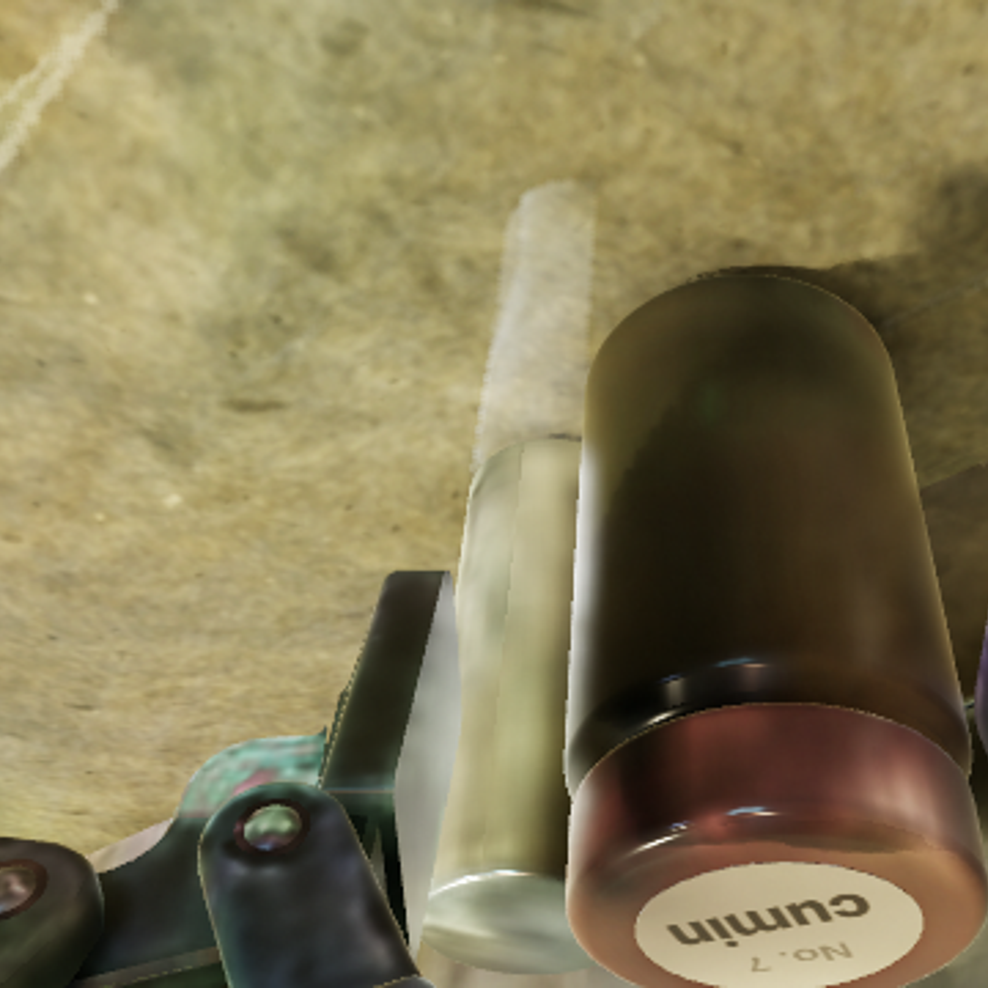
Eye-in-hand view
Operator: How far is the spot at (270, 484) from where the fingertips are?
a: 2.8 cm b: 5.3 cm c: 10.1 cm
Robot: c
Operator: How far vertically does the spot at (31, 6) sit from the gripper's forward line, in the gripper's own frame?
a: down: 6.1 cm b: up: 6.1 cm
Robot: b
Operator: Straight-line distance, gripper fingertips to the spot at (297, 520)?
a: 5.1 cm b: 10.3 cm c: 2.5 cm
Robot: b
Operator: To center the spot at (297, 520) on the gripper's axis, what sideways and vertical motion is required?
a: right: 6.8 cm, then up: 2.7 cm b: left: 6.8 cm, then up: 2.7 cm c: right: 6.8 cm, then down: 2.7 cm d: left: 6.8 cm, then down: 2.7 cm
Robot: d
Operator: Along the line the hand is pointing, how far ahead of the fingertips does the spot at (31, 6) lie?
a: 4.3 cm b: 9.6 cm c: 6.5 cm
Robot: a
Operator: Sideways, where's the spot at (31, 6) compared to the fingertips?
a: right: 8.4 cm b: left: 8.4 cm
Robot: b
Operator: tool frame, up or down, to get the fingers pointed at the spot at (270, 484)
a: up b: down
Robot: b
